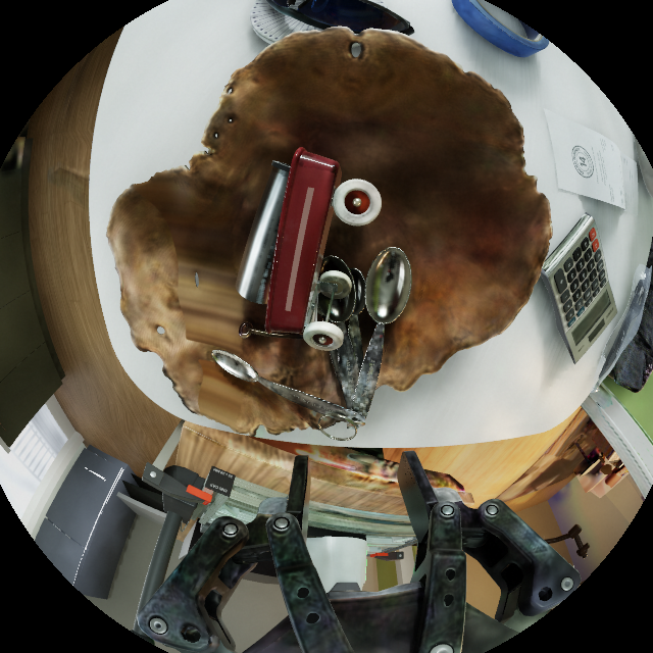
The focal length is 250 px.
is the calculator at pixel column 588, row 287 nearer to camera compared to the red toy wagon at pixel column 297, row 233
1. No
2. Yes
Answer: 1
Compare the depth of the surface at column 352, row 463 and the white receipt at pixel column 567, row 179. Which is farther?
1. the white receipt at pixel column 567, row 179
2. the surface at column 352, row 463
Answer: 2
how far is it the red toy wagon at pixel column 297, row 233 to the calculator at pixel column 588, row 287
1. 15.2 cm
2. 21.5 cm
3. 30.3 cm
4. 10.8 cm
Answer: 3
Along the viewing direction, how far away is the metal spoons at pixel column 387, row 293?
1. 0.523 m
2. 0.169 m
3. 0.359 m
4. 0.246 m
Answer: 2
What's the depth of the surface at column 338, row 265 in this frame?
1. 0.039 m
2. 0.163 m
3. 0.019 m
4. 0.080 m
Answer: 2
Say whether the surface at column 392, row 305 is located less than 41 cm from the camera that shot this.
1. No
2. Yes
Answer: 2
